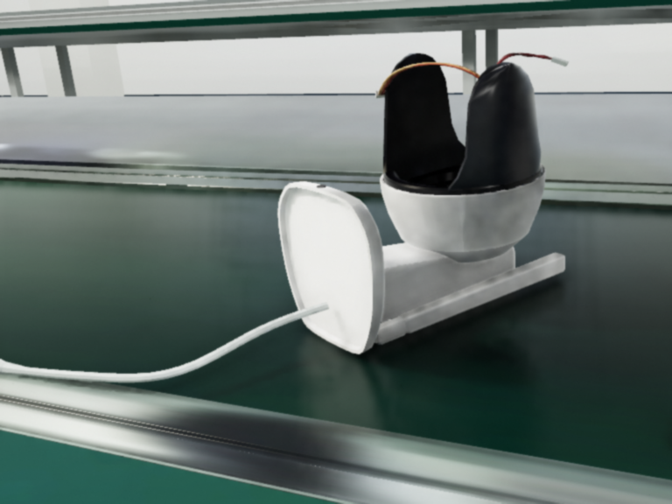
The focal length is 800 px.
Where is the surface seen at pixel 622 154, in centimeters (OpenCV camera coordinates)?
(24.9, -8.5, 69.3)

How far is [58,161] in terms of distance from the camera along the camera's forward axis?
2.764 ft

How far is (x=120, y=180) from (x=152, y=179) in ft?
0.106

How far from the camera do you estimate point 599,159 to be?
683mm

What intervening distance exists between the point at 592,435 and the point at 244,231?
0.333 meters

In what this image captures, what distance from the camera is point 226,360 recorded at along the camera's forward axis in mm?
406

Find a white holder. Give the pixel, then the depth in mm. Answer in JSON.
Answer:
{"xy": [394, 282], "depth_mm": 405}

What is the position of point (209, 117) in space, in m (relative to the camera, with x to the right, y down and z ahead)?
(-0.160, -0.170, 1.006)

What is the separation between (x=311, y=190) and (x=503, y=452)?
154 mm

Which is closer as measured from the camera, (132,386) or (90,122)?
(132,386)

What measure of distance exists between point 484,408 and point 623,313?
119 mm

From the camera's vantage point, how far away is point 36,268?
1.819 ft

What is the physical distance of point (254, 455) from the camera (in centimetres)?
32.0

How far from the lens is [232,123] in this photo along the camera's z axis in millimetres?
958

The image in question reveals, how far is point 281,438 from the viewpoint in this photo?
32.9 cm

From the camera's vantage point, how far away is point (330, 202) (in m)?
0.381

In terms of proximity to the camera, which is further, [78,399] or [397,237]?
[397,237]

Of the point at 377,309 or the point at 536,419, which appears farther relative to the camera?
the point at 377,309
